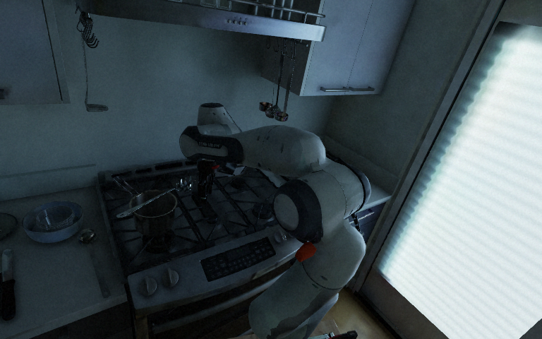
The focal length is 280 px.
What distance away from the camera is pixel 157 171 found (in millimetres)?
1386

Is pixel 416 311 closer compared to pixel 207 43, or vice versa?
pixel 207 43

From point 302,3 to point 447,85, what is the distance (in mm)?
827

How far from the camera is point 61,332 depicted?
846 mm

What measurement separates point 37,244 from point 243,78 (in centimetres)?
110.3

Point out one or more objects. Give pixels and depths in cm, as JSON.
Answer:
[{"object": "cabinet door", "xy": [388, 14], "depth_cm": 137.3}, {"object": "dark handled utensil", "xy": [10, 310], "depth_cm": 77.2}]

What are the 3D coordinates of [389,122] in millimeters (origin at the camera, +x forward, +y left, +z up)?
(1648, -690, 272)

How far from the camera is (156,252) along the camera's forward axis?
3.472 feet

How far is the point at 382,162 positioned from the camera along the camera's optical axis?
5.669 ft

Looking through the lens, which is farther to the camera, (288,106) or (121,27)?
(288,106)

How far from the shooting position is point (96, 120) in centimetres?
118.7

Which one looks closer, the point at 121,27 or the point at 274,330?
the point at 274,330

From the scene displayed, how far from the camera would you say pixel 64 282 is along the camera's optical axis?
2.905ft

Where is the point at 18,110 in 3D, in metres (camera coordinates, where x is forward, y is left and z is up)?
(1.029, 0.914, 0.213)

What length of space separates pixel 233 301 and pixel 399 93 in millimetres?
1350

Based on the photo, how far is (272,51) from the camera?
55.51 inches

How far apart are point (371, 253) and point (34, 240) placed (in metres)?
1.81

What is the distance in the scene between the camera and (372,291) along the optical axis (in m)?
1.99
